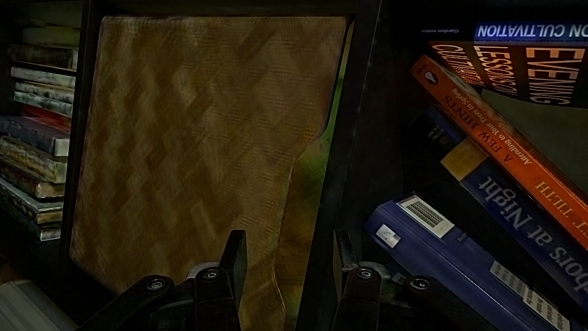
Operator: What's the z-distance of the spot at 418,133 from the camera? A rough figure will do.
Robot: 12 in.
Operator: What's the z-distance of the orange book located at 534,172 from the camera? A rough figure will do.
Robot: 9 in.
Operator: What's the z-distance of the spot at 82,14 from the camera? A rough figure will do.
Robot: 17 in.
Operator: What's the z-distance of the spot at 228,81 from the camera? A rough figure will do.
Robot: 12 in.
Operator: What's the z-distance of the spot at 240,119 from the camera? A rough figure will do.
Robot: 12 in.
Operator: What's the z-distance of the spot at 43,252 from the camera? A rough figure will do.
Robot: 20 in.
